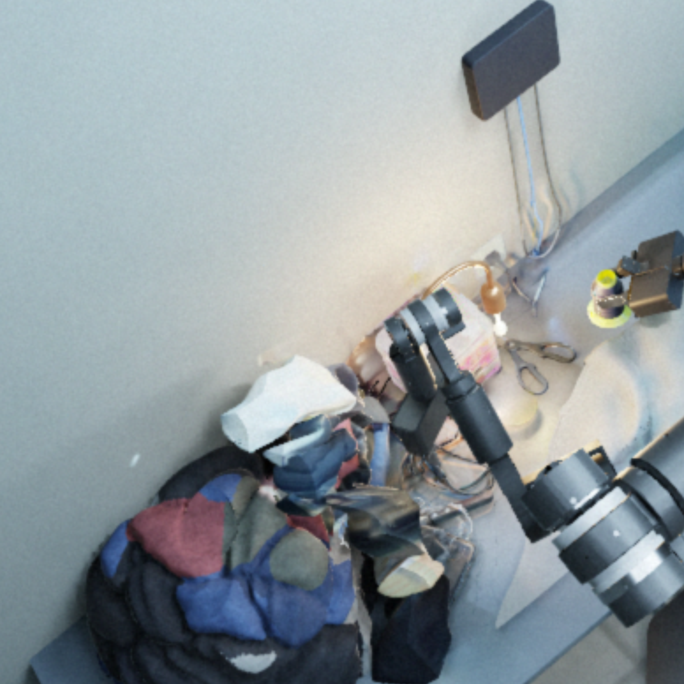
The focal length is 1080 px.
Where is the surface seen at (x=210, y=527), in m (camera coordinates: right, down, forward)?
(-0.214, 0.304, 1.768)

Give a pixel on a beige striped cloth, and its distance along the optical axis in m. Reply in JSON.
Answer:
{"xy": [401, 572], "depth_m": 1.695}

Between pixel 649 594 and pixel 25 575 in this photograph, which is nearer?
pixel 649 594

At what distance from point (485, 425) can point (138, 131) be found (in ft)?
2.055

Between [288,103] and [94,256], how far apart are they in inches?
13.79

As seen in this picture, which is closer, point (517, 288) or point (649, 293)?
point (649, 293)

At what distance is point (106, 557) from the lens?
5.936ft

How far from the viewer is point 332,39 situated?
1533mm

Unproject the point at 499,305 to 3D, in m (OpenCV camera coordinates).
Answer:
(0.255, -0.058, 1.741)

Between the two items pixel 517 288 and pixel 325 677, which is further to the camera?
pixel 517 288

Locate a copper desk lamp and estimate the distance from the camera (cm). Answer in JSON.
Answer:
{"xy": [459, 468], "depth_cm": 192.7}

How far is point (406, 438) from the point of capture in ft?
5.353

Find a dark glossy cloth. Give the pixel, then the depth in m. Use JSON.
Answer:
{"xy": [394, 519], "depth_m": 1.680}

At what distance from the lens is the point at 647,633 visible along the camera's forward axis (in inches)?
93.25

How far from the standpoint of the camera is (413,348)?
1560 mm

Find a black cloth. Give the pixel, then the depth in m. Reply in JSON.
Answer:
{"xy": [415, 654], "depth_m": 1.706}

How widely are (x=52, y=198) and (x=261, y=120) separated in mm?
321

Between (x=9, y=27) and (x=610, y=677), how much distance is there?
6.111ft

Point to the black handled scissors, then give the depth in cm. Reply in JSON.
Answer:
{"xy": [506, 344], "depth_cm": 204.2}

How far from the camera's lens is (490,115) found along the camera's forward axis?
1792 millimetres

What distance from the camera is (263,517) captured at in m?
1.744

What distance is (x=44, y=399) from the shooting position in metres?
1.597
